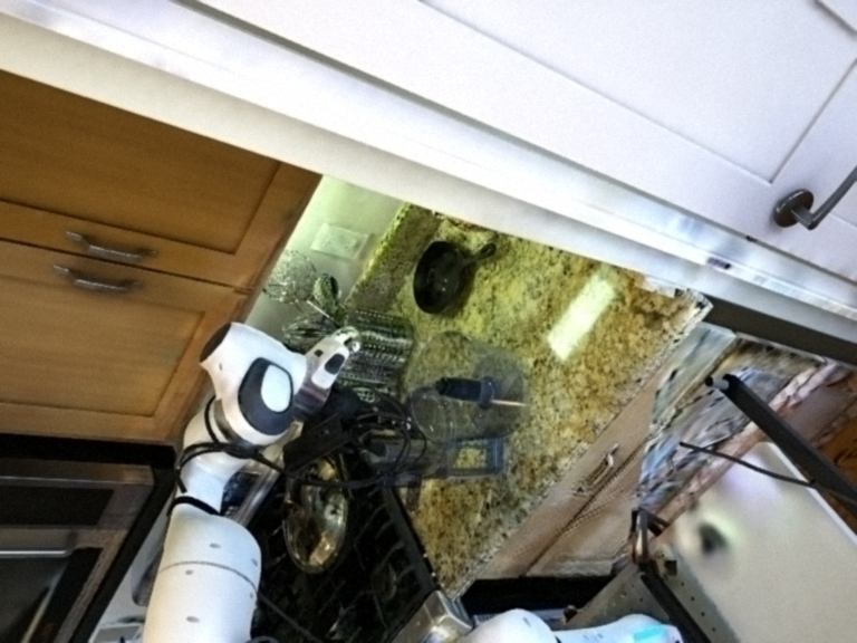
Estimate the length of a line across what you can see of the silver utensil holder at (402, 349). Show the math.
Actual size ≈ 11.6 cm
Edge pixels: (368, 363), (379, 311)
Size in the image = sqrt((379 - 368)^2 + (363 - 311)^2) = 53 px
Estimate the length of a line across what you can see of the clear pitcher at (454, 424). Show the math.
Actual size ≈ 24.5 cm
Edge pixels: (435, 470), (490, 345)
Size in the image = sqrt((490 - 435)^2 + (470 - 345)^2) = 137 px
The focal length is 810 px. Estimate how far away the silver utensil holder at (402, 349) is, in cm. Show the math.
Depth = focal length * actual size / size in the image = 810 * 11.6 / 53 = 177.3 cm
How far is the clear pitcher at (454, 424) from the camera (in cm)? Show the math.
Depth = focal length * actual size / size in the image = 810 * 24.5 / 137 = 144.9 cm
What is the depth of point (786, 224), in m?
1.169
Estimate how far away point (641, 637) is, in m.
1.158
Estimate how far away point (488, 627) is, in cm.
98.7
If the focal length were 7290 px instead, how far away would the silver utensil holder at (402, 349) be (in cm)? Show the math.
Depth = focal length * actual size / size in the image = 7290 * 11.6 / 53 = 1595.5 cm
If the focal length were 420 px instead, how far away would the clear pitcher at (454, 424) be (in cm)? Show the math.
Depth = focal length * actual size / size in the image = 420 * 24.5 / 137 = 75.1 cm
